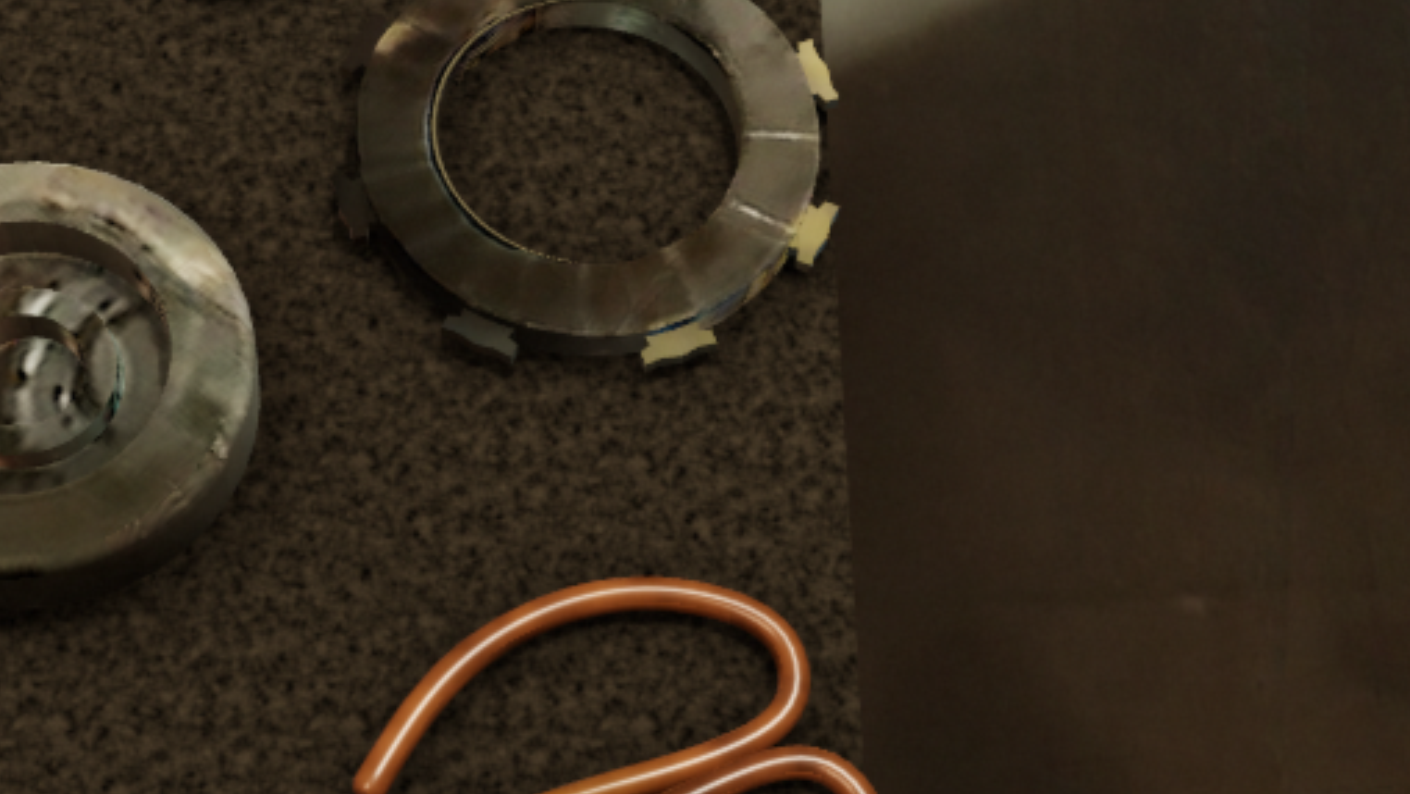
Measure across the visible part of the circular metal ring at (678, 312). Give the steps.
Physical size ≈ 11.1 cm
Opposite edges: (355, 134), (818, 162)
Apparent size = √((818 - 355)² + (162 - 134)²) = 464 px
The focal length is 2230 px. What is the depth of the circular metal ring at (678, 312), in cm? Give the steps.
Depth = focal length × physical size / apparent size = 2230 × 11.1 / 464 = 53.3 cm
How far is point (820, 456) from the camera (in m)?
0.52
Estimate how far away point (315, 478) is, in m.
0.51
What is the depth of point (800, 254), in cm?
53.3
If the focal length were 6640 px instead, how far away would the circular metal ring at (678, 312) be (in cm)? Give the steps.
Depth = focal length × physical size / apparent size = 6640 × 11.1 / 464 = 158.8 cm
